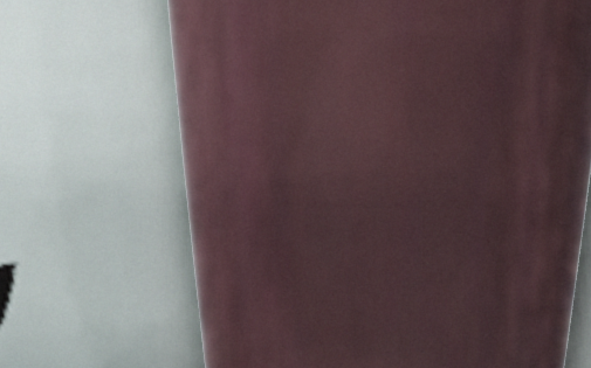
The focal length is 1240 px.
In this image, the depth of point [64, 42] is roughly 52 mm.
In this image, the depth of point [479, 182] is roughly 45 mm.
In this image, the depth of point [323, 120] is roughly 45 mm.
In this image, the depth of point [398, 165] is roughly 45 mm.
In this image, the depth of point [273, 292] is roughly 50 mm.
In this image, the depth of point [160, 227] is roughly 56 mm.
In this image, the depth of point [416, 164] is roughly 45 mm.
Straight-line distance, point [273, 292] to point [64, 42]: 13 mm.
